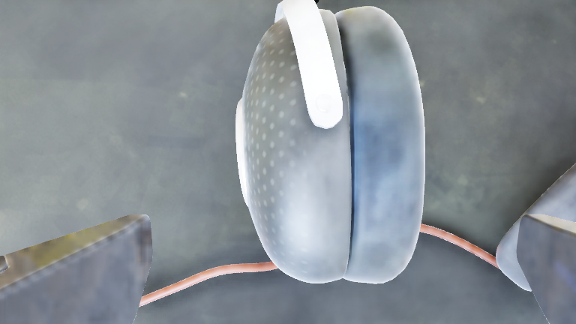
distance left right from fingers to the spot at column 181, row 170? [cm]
6.2 centimeters to the left, approximately.
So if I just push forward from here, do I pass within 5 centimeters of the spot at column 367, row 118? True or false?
True
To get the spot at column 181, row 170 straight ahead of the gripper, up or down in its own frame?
The gripper should go down.
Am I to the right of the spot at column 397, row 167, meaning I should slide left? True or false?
False
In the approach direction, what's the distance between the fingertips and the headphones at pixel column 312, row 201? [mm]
About 45 millimeters.
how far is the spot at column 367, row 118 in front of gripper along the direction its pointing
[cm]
4.9 centimeters.
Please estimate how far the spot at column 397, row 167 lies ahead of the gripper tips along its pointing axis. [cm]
Approximately 4.4 centimeters.
